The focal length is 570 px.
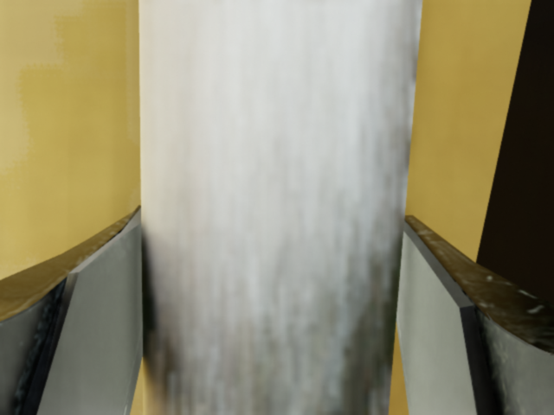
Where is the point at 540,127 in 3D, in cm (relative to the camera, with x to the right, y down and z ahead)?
(9.3, -2.8, 20.2)

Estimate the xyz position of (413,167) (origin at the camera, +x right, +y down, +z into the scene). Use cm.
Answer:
(5.1, -1.5, 21.5)

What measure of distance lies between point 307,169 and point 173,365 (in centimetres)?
5.1

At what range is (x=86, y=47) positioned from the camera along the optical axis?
17.4cm

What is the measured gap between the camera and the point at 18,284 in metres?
0.093

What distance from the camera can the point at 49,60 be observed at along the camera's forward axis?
17.2 cm

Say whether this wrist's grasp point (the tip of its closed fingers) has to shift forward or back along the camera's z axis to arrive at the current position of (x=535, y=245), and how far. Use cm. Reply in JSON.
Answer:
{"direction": "forward", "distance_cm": 6.1}

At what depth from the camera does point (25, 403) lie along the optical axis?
8.3 centimetres

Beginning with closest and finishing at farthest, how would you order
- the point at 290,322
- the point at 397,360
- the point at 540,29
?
the point at 290,322 → the point at 540,29 → the point at 397,360

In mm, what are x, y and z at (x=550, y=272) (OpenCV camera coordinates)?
(93, 22, 196)

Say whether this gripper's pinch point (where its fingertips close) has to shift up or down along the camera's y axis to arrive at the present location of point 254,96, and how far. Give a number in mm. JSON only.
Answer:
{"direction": "up", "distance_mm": 20}

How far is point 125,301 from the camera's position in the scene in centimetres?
12.0

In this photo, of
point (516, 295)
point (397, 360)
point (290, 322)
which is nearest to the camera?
point (516, 295)

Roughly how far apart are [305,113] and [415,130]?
0.387ft

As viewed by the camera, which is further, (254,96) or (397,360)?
(397,360)

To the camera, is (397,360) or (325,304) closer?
(325,304)

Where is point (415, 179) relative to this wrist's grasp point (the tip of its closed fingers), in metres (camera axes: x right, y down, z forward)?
(0.053, -0.011, 0.075)

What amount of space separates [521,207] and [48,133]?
0.544ft

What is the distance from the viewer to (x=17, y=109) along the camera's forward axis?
174mm

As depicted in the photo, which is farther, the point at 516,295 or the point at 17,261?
the point at 17,261

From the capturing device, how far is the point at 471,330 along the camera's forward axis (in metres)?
0.086

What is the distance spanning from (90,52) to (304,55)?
0.098m

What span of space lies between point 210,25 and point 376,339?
2.83 inches

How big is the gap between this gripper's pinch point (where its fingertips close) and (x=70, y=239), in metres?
0.082

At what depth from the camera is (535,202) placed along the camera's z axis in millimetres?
204

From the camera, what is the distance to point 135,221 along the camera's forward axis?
0.421 ft
